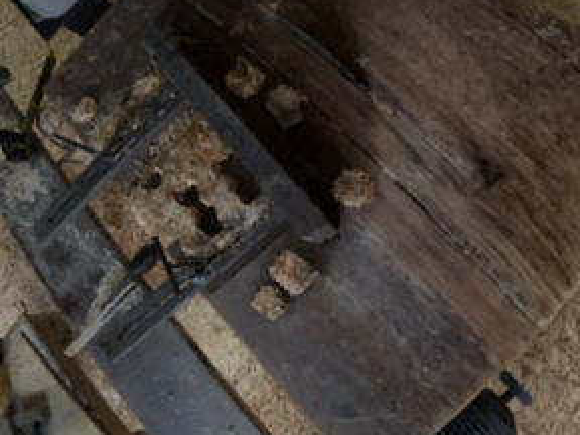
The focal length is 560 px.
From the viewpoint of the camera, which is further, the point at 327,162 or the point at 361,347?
the point at 327,162

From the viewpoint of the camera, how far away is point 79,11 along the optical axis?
1243mm

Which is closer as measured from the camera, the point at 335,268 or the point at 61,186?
the point at 335,268

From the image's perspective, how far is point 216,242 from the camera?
0.946 meters

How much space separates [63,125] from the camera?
3.942 ft

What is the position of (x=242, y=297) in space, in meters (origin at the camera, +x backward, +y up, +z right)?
(-0.953, -0.138, -0.081)

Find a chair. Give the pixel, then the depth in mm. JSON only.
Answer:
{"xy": [87, 423], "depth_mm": 1335}

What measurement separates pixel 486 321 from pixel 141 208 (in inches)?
25.06

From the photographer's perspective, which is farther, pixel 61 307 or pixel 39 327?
pixel 39 327

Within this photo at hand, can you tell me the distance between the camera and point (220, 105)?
92.1cm

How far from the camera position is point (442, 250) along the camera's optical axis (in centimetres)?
86.7

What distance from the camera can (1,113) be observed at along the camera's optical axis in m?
1.347

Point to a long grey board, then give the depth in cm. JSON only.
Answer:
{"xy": [168, 409], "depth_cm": 108.1}

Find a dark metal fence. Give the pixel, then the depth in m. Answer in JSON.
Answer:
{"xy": [313, 226], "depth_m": 0.844}

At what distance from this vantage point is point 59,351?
145.5 cm

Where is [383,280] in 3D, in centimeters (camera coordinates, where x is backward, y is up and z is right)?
(-88.8, -10.2, 15.2)

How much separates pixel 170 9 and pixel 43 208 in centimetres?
56.8

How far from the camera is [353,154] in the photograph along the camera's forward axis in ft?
3.061

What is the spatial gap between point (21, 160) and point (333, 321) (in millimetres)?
881

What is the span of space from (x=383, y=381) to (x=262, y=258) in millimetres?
292
